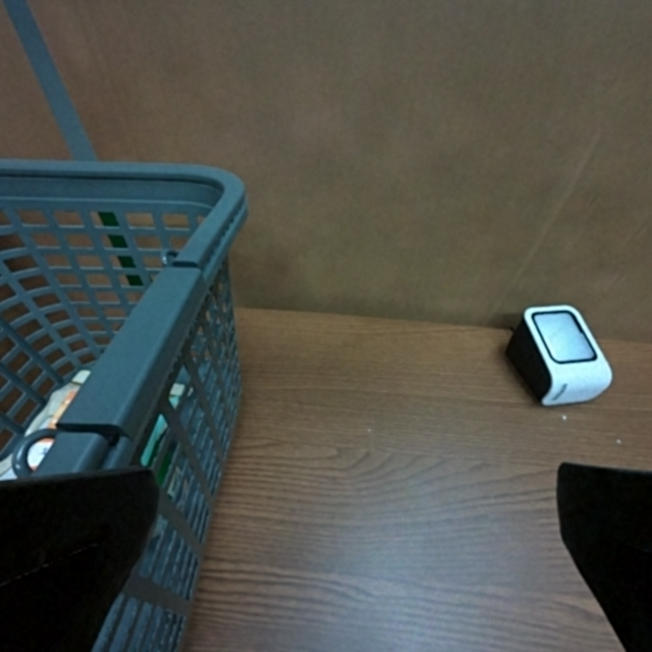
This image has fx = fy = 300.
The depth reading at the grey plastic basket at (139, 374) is 0.11 m.
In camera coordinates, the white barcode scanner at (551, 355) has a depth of 0.41 m.
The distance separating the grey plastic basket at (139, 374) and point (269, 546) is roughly 0.28 m.
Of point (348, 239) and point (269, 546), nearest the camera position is point (269, 546).
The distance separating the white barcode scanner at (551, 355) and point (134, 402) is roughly 0.48 m.
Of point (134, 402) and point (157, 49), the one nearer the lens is point (134, 402).
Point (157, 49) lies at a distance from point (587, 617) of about 0.70 m.
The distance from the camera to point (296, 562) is 0.29 m.
